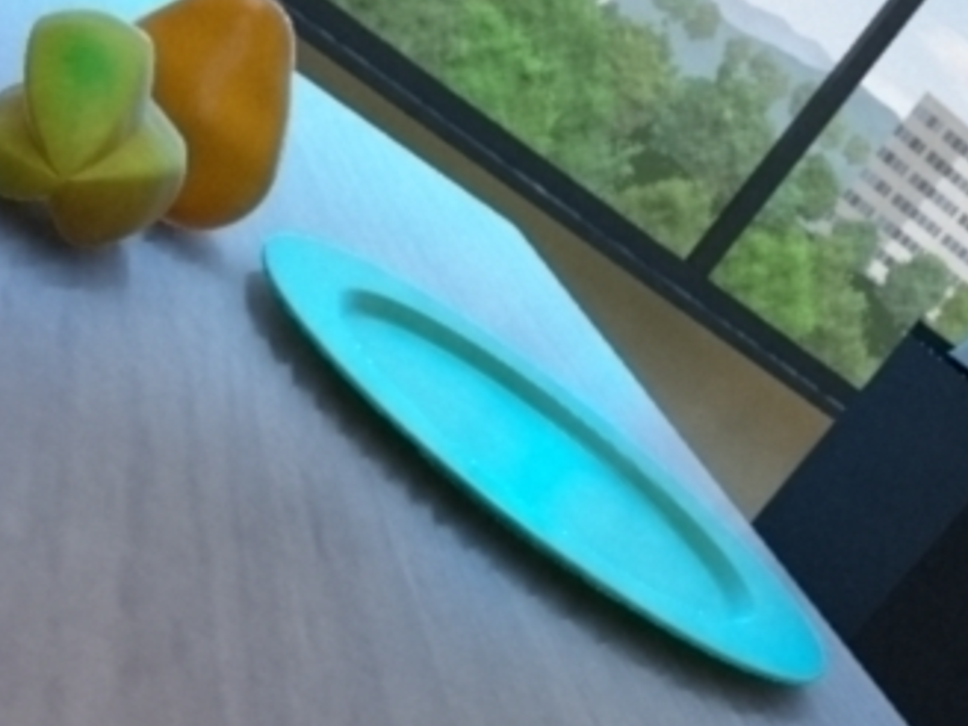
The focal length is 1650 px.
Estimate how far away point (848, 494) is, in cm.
90.9
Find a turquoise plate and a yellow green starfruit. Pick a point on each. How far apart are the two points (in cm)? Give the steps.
Turquoise plate: at (547, 500), depth ≈ 55.7 cm
Yellow green starfruit: at (81, 90), depth ≈ 42.6 cm
Difference in the image plane ≈ 16.7 cm
Depth difference = 55.7 − 42.6 = 13.1 cm
Distance = √(difference in the image plane² + depth difference²) = √(16.7² + 13.1²) = 21.2 cm
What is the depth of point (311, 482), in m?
0.427
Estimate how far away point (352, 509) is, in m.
0.431
